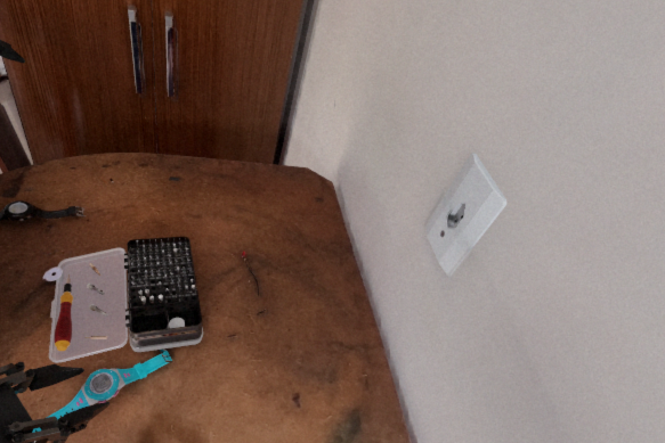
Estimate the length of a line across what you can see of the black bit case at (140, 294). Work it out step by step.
Physical span: about 19.8 cm
Edge pixels: (51, 306), (197, 287)
Span in the image = sqrt((197 - 51)^2 + (306 - 287)^2) = 147 px
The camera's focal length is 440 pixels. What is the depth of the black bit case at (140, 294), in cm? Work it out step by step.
Depth = focal length * physical span / span in the image = 440 * 19.8 / 147 = 59.3 cm
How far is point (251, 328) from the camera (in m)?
0.639
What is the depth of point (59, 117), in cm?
124.8
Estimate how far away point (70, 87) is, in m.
1.184
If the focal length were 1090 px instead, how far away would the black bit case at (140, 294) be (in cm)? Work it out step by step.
Depth = focal length * physical span / span in the image = 1090 * 19.8 / 147 = 146.8 cm
